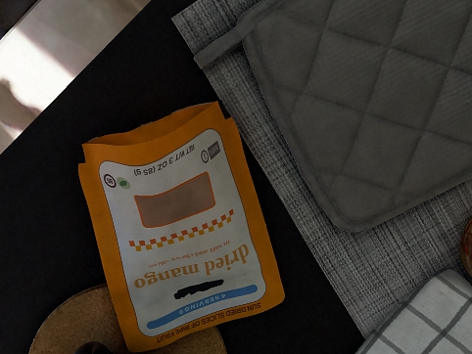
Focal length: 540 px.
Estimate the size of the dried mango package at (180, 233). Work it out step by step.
Real size ≈ 18.4 cm
Edges: (148, 123), (207, 327)
Size in the image = √((207 - 148)² + (327 - 123)²) = 212 px
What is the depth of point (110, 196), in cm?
42.0
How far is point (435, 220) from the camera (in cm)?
47.4
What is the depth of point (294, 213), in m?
0.465
